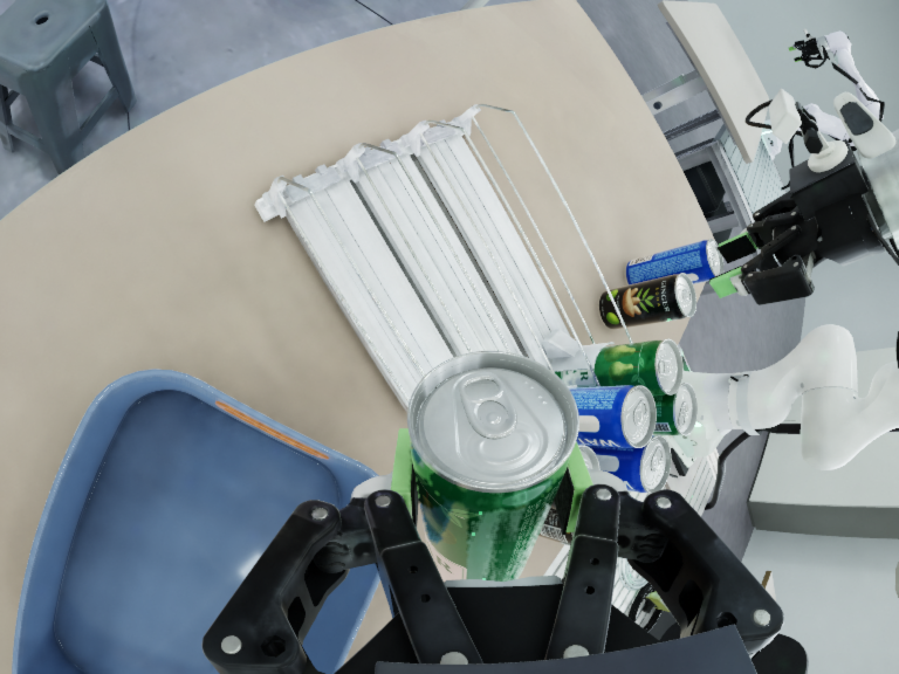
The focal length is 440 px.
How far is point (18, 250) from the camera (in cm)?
21.4
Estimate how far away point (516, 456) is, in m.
0.122
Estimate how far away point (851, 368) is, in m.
0.526
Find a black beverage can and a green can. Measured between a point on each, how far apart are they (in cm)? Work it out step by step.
Black beverage can: at (647, 295), depth: about 47.3 cm
Green can: at (494, 448), depth: about 12.4 cm
Difference in the image plane: about 22.9 cm
Depth difference = 47.3 - 12.4 = 34.9 cm
Total distance = sqrt(difference in the image plane^2 + depth difference^2) = sqrt(22.9^2 + 34.9^2) = 41.7 cm
